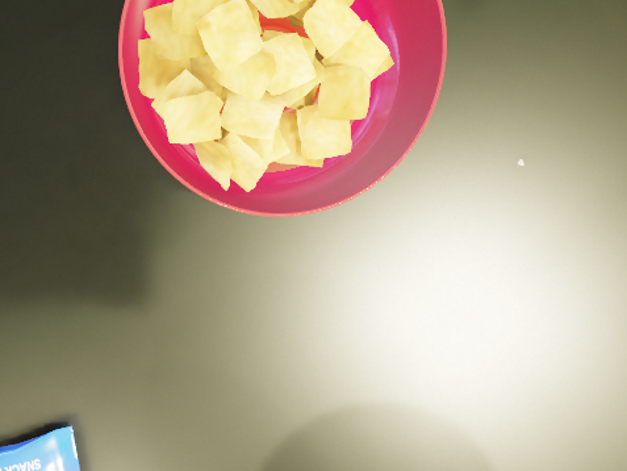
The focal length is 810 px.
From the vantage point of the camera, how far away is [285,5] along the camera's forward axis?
316 millimetres

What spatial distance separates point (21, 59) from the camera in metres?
0.329

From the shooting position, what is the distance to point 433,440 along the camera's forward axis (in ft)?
1.201

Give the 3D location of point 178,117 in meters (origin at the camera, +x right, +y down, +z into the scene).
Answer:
(-0.051, -0.044, 0.304)

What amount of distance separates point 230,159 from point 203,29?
0.158 ft

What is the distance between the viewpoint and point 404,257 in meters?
0.360

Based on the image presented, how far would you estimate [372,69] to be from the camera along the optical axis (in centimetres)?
33.7

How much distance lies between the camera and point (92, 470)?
34.1 cm

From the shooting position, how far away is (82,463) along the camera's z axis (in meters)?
0.341

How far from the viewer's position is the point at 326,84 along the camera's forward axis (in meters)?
0.332

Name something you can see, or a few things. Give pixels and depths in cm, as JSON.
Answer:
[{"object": "pale yellow square snack", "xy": [250, 71], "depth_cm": 31.3}]

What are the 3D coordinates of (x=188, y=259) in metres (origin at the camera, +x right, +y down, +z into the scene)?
(-0.054, 0.010, 0.344)

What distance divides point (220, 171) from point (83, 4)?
91 mm
